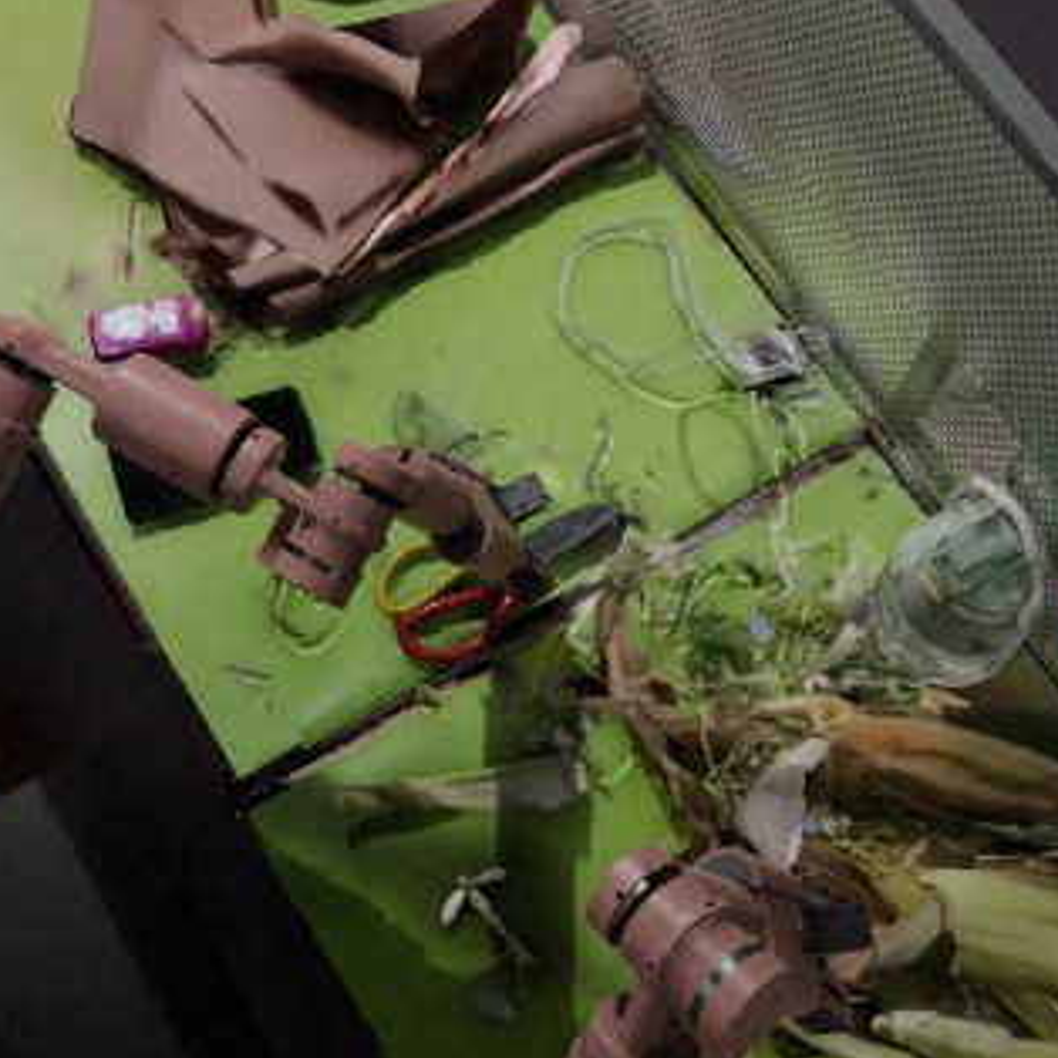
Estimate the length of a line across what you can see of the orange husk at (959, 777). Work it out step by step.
Actual size: about 6.3 cm
Edge pixels: (957, 814), (963, 728)
Size in the image = sqrt((963 - 957)^2 + (814 - 728)^2) = 86 px
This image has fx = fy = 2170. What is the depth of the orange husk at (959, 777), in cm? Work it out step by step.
Depth = focal length * actual size / size in the image = 2170 * 6.3 / 86 = 159.0 cm
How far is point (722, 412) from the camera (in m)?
1.80
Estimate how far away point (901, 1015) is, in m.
1.54
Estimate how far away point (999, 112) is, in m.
1.47
